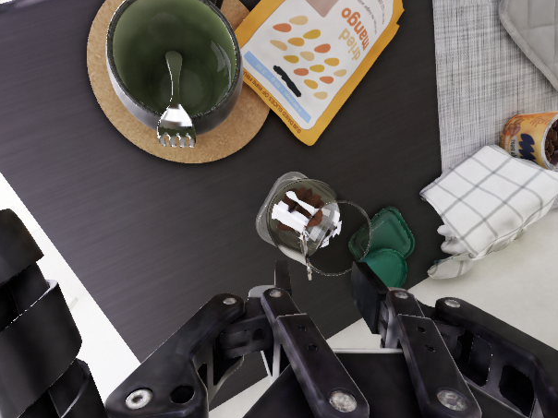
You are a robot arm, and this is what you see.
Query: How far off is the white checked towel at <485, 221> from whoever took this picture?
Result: 38.6 centimeters
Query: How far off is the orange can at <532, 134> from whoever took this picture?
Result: 40.5 centimeters
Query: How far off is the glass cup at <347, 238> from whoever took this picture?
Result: 31.4 centimeters
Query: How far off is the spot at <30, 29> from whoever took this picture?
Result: 26.4 centimeters
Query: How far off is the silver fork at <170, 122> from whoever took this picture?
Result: 19.6 centimeters
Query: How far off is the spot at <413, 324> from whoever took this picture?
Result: 9.7 centimeters
